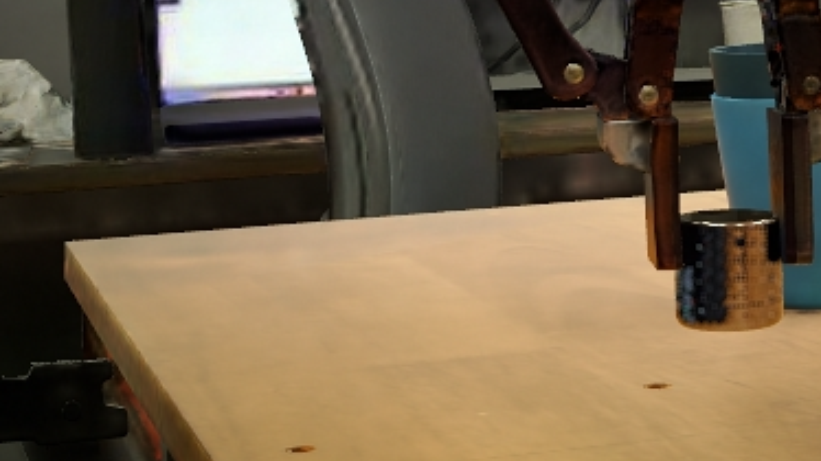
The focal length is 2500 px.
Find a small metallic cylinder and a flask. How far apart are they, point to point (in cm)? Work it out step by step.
Small metallic cylinder: at (732, 279), depth ≈ 62.0 cm
Flask: at (95, 20), depth ≈ 232.3 cm
Difference in the image plane ≈ 58.7 cm
Depth difference = 232.3 - 62.0 = 170.3 cm
Distance = sqrt(difference in the image plane^2 + depth difference^2) = sqrt(58.7^2 + 170.3^2) = 180.1 cm
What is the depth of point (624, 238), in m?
1.200
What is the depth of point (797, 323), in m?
0.941
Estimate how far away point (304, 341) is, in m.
0.946
